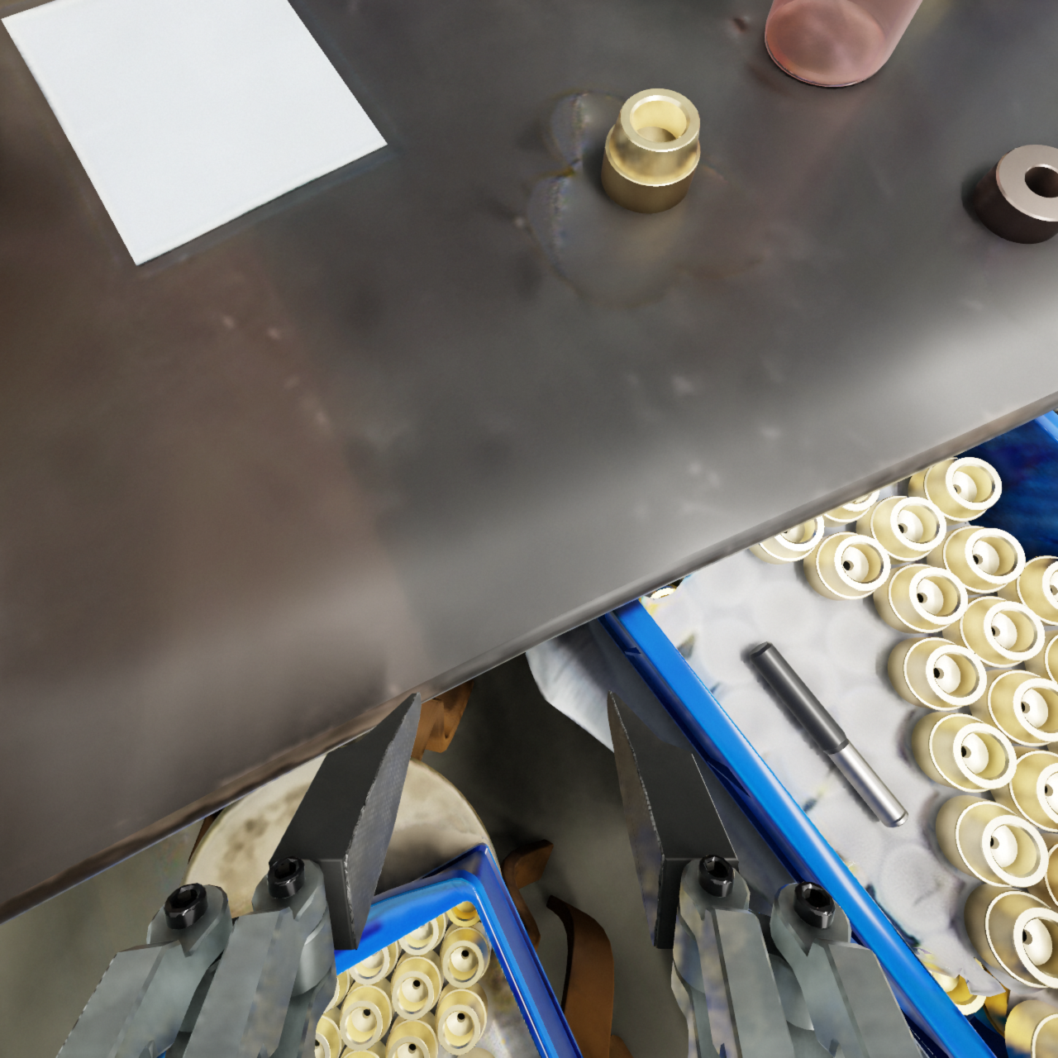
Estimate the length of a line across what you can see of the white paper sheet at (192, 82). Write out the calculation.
Physical span ~ 12.4 cm
Edges: (73, 148), (302, 22)
Apparent span = sqrt((302 - 73)**2 + (148 - 22)**2) = 261 px
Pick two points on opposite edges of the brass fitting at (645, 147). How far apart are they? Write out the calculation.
Physical span ~ 4.0 cm
Edges: (607, 135), (696, 165)
Apparent span = sqrt((696 - 607)**2 + (165 - 135)**2) = 94 px
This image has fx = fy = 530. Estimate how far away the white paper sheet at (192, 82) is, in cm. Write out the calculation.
Depth = focal length * physical span / apparent span = 530 * 12.4 / 261 = 25.2 cm
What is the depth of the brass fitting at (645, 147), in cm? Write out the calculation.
Depth = focal length * physical span / apparent span = 530 * 4.0 / 94 = 22.6 cm
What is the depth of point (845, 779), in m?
0.300
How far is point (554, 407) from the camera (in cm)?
21.1
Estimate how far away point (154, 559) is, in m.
0.196
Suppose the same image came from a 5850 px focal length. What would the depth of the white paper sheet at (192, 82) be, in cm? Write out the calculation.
Depth = focal length * physical span / apparent span = 5850 * 12.4 / 261 = 277.9 cm
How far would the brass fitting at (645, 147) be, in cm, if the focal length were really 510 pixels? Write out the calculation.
Depth = focal length * physical span / apparent span = 510 * 4.0 / 94 = 21.7 cm
